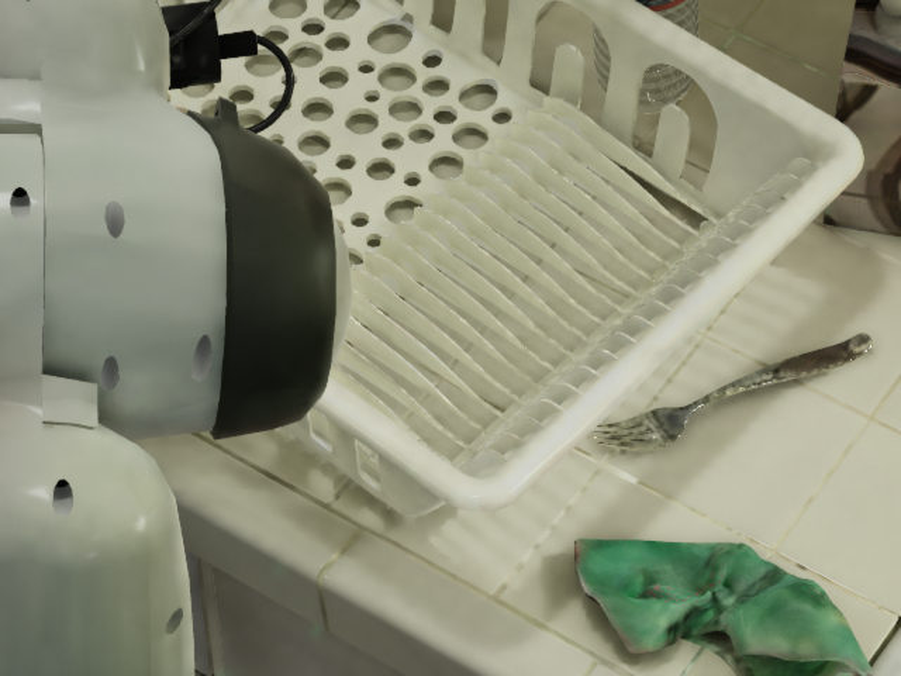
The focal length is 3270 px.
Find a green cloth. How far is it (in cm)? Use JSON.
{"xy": [786, 635], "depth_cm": 172.9}
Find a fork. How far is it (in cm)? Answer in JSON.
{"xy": [666, 418], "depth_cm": 186.9}
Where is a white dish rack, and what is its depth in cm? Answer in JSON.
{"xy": [753, 217], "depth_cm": 183.6}
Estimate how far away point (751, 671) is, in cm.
176.4
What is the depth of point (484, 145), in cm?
199.2
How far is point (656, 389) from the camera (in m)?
1.888
